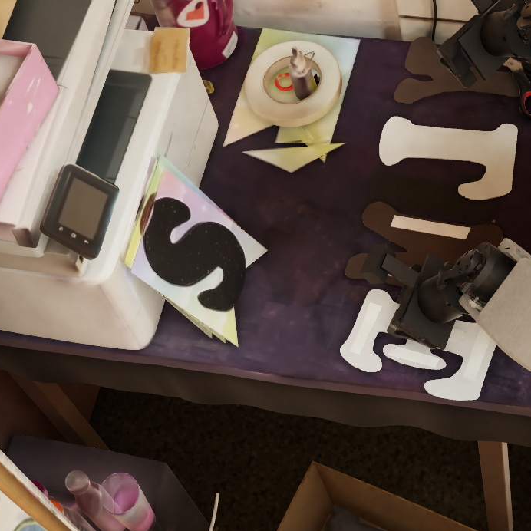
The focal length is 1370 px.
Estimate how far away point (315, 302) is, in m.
1.819
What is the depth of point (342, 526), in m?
2.420
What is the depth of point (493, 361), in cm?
174.0
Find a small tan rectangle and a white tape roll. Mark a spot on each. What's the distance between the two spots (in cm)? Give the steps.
Small tan rectangle: at (166, 42), depth ≈ 180.0 cm
White tape roll: at (268, 113), depth ≈ 194.3 cm
Difference in the image plane ≈ 15.2 cm
Depth difference = 194.3 - 180.0 = 14.3 cm
Distance = sqrt(difference in the image plane^2 + depth difference^2) = sqrt(15.2^2 + 14.3^2) = 20.9 cm
